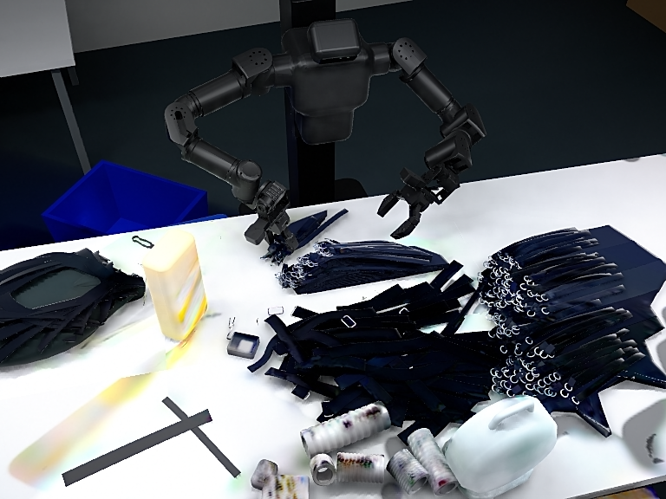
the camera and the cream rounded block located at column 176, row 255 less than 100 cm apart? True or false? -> false
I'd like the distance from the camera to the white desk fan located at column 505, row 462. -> Looks like 144 cm.
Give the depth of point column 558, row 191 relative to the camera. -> That's 238 cm.
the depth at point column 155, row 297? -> Its depth is about 179 cm.
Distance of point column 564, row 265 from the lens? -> 201 cm, roughly.
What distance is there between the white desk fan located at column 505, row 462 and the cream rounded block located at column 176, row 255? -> I get 93 cm.
